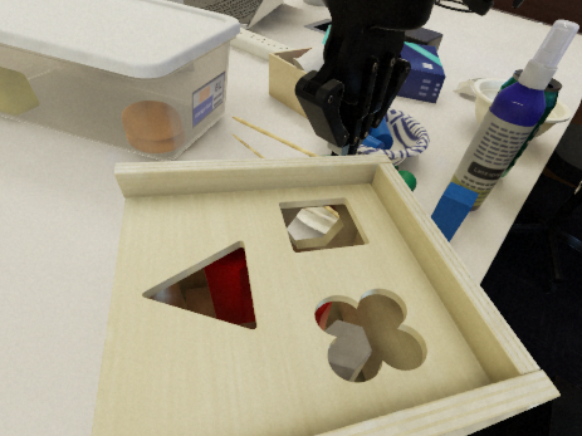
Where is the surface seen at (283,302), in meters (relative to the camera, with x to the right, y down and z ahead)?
(-0.001, 0.034, 0.112)

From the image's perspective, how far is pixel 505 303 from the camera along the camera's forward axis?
1.132 metres

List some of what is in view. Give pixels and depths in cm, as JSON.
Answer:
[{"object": "blue spray bottle", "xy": [505, 118], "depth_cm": 30.0}, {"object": "blue rectangular block", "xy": [451, 211], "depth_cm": 28.8}, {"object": "plastic container", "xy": [196, 96], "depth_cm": 40.1}]

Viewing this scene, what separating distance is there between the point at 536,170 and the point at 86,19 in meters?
0.610

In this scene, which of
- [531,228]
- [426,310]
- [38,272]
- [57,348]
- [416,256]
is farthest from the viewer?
[531,228]

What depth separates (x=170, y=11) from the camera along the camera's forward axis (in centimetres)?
44.7

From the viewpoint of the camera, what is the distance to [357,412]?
8.2 cm

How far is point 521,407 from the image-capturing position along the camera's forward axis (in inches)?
2.83

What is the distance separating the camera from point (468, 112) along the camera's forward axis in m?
0.603

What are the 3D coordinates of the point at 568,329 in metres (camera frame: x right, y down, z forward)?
(1.127, 0.456, 1.044)

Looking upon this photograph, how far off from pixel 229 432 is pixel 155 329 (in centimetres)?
4.3

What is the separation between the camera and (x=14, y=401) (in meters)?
0.191

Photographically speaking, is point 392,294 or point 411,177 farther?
point 411,177

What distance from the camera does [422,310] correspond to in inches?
4.38

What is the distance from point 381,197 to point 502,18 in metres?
1.694

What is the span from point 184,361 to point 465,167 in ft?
1.180

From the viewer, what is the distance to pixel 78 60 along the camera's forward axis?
322 mm

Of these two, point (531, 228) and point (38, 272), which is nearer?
point (38, 272)
